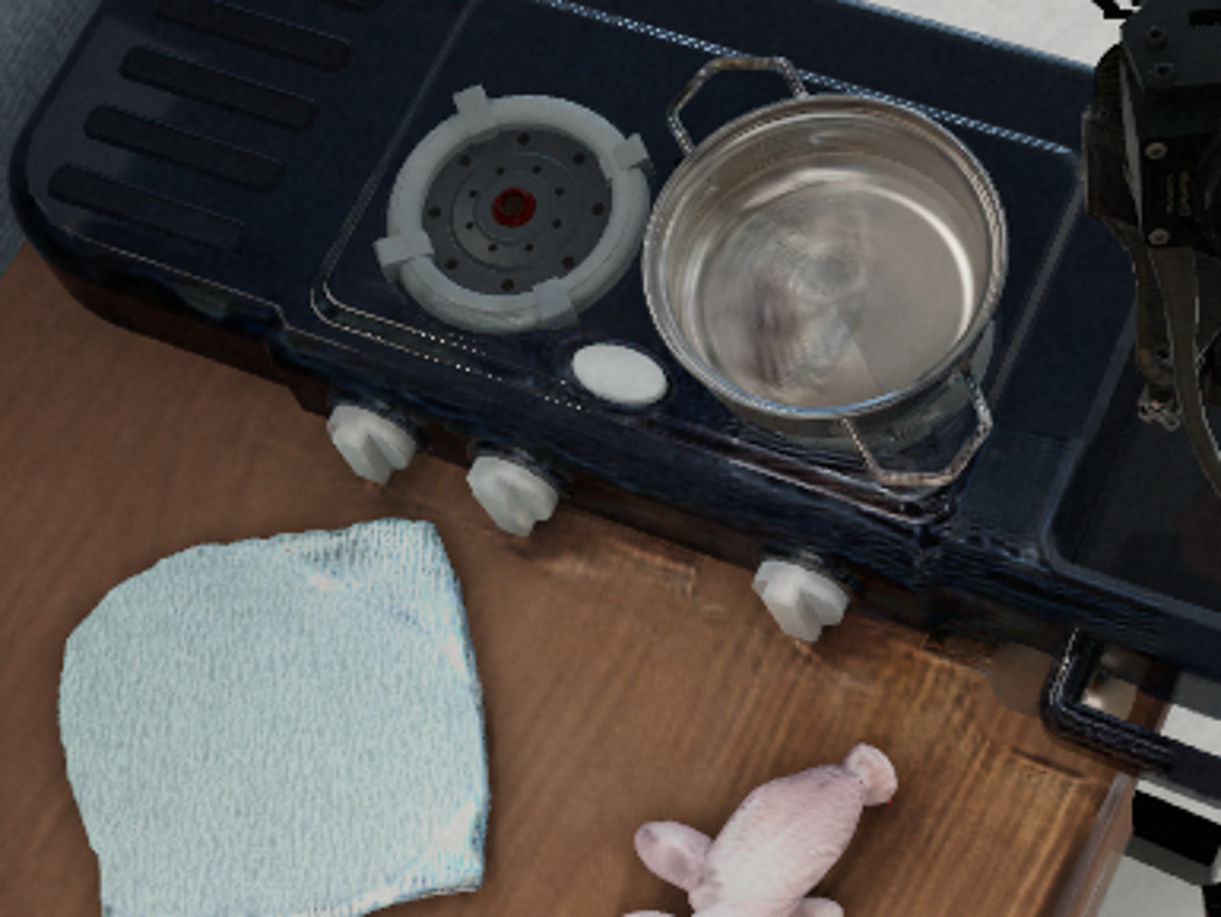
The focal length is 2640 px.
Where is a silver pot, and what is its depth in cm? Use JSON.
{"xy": [835, 255], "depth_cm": 76.2}
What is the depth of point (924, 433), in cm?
74.1
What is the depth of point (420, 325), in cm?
78.7
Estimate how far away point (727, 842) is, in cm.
72.6
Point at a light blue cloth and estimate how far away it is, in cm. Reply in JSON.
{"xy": [334, 721], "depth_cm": 77.4}
